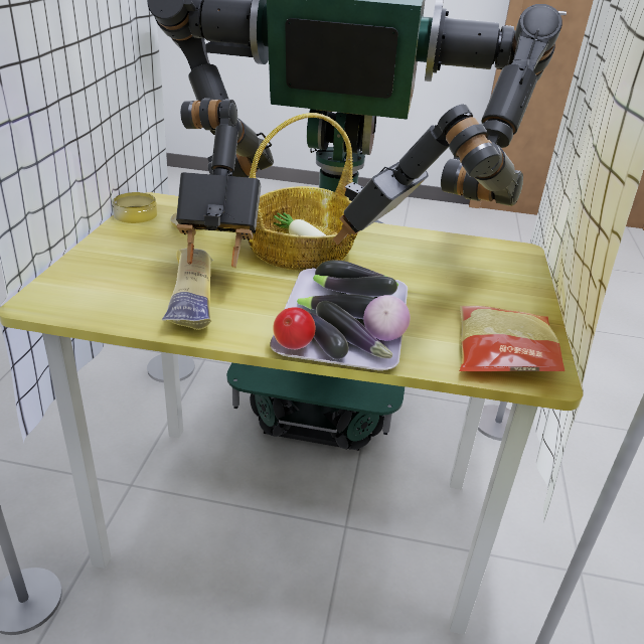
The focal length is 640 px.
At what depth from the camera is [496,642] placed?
4.713ft

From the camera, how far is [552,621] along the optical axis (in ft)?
3.804

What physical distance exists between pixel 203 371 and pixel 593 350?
147.6 cm

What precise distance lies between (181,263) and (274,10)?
1.882ft

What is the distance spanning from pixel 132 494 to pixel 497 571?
3.198 feet

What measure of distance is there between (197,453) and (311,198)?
85.8 centimetres

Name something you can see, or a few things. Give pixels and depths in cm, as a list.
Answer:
- purple onion (383, 326): 107.0 cm
- dark eggplant (330, 283): 121.4 cm
- round gold tin (145, 210): 143.1 cm
- long food package (190, 302): 107.9 cm
- red pasta bag (504, 339): 105.7 cm
- red tomato (291, 327): 101.2 cm

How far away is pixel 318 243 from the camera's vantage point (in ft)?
4.083

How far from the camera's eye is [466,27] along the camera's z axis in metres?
1.330

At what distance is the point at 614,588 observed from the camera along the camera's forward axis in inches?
61.98

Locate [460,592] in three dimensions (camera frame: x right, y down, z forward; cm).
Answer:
(29.9, 58.3, 137.6)

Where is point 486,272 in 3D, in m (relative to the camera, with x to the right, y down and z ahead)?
(0.347, -0.105, 1.344)

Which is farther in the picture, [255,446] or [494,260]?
[255,446]

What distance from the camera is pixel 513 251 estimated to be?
1439 mm

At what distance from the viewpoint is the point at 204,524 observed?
1657 mm

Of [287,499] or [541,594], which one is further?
[287,499]

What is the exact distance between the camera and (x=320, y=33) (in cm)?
133.3

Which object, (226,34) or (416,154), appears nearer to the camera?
(416,154)
